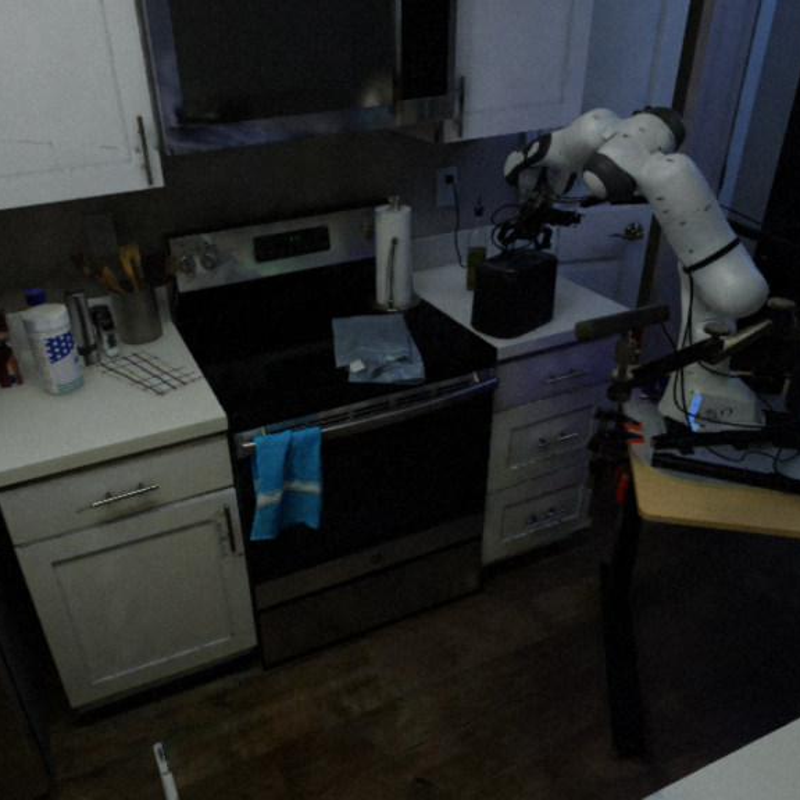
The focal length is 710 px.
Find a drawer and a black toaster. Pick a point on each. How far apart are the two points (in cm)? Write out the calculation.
Drawer: at (64, 514), depth ~ 165.4 cm
Black toaster: at (514, 311), depth ~ 192.0 cm
Difference across the image ~ 122.5 cm
Depth difference = 192.0 - 165.4 = 26.6 cm
Distance = sqrt(difference across the image**2 + depth difference**2) = sqrt(122.5**2 + 26.6**2) = 125.4 cm
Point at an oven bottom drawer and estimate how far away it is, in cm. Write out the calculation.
Pixel: (407, 589)
Opposite edges: (258, 636), (480, 566)
Size in the image = sqrt((480 - 258)**2 + (636 - 566)**2) = 233 px
Physical size ~ 74.9 cm
Distance = focal length * physical size / size in the image = 710 * 74.9 / 233 = 228.2 cm
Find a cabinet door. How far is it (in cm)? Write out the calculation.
Pixel: (163, 560)
Opposite edges: (43, 628), (245, 560)
Size in the image = sqrt((245 - 43)**2 + (628 - 560)**2) = 213 px
Physical size ~ 52.7 cm
Distance = focal length * physical size / size in the image = 710 * 52.7 / 213 = 175.7 cm
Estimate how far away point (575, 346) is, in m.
2.052
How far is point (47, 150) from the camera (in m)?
1.587
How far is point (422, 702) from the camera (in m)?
2.033
